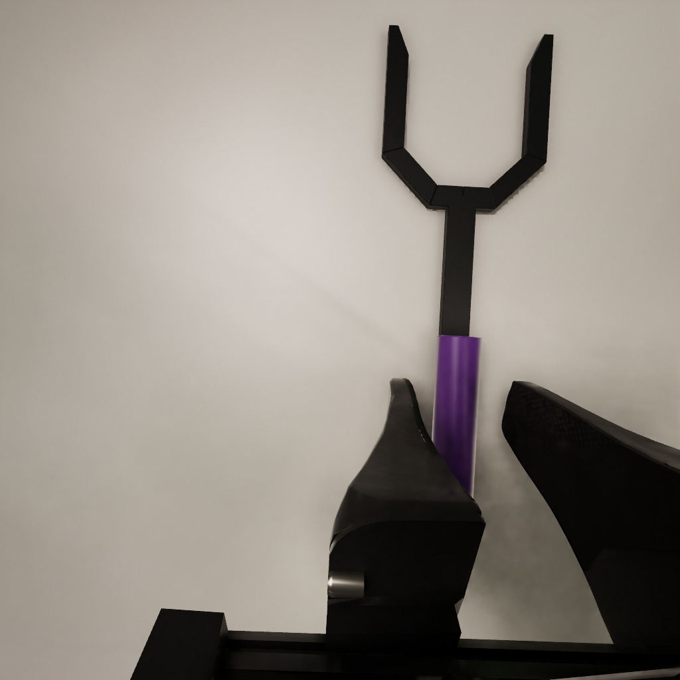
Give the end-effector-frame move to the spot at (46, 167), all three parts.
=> Shift 17.4 cm to the left, 7.9 cm up and 5.3 cm forward.
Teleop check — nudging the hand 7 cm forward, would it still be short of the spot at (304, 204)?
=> no
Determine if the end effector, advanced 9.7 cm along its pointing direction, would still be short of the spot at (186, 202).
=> no
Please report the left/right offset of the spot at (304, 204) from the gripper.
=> My estimate is 6.2 cm to the left.
